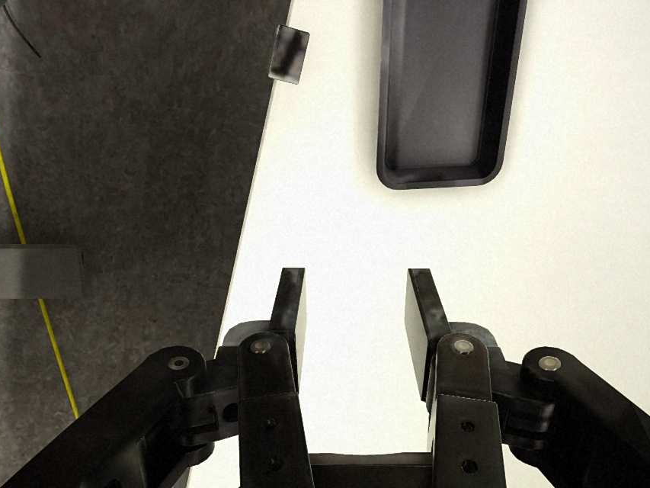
Q: How far away from the viewer does point <72, 252> sit?
A: ~1.197 meters
Q: what depth is the black tray seen at <474, 76> at
A: ~0.463 meters
Q: For this image, is point <83, 207> less than 0.6 meters away from the camera?
A: nope
Q: Point <136, 74> closer than 0.64 meters to the lens?
A: nope
